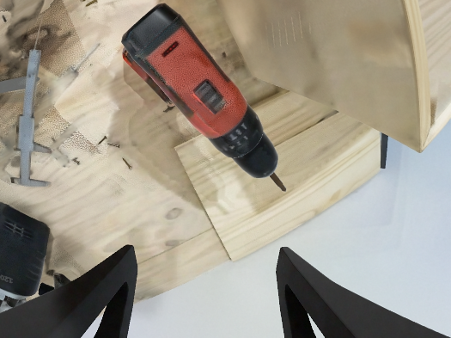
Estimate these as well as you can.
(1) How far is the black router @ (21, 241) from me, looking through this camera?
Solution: Roughly 367 millimetres.
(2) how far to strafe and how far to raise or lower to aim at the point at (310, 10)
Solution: Right: 91 millimetres and up: 109 millimetres.
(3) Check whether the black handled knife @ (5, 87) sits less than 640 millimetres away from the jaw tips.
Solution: Yes.
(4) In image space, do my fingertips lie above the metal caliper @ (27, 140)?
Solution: No.
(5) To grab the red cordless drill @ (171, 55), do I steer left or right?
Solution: Left.
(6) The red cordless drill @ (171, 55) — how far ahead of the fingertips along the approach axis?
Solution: Roughly 131 millimetres.
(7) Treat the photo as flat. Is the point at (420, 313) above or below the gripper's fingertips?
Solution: Below.
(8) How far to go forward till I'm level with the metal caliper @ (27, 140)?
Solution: Roughly 284 millimetres.
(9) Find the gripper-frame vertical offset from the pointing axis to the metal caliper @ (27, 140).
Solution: Down: 59 millimetres.
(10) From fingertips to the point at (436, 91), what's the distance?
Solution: Roughly 257 millimetres.
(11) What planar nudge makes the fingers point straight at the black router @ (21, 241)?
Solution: Left: 309 millimetres and down: 207 millimetres.
